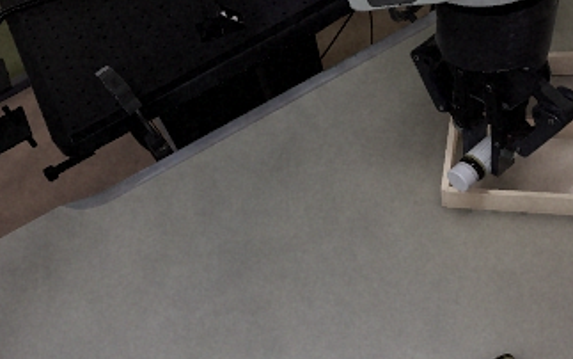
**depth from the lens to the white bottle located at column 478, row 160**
0.509 meters

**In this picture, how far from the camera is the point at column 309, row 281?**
0.569 meters

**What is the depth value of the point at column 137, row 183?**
0.704 meters

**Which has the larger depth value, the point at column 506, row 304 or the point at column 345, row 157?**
The point at column 345, row 157

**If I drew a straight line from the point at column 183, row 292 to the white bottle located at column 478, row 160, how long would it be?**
0.296 meters

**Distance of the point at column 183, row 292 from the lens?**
0.593 meters

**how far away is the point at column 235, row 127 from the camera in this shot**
0.729 meters

